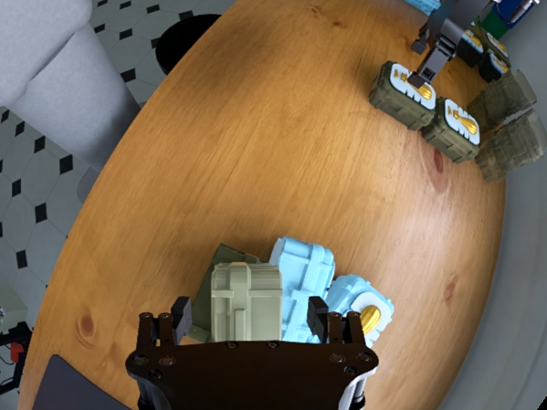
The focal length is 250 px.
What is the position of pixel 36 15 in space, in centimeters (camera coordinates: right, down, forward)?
(-22.6, -18.5, 11.2)

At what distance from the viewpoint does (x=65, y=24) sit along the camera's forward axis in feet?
0.498

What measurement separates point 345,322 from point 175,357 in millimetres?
85

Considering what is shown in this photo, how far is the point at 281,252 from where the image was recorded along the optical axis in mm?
214

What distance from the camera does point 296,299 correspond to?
0.671 ft

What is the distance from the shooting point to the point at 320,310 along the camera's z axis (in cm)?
12.8

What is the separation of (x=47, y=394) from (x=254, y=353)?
0.408 m

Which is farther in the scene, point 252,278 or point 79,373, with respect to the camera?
point 79,373

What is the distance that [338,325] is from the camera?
0.354 ft

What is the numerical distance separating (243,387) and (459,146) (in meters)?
0.402

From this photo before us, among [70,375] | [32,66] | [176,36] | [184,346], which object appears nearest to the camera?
[184,346]

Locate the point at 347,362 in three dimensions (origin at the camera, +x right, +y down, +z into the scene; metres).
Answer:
(0.028, 0.055, 0.075)

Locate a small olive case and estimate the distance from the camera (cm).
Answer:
(449,128), 29.3 cm

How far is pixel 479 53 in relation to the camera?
0.368 meters

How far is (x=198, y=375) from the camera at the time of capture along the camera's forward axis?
0.066 m

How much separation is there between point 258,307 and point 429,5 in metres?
0.740

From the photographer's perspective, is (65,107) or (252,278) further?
(65,107)

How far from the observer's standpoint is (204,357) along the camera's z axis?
77 millimetres
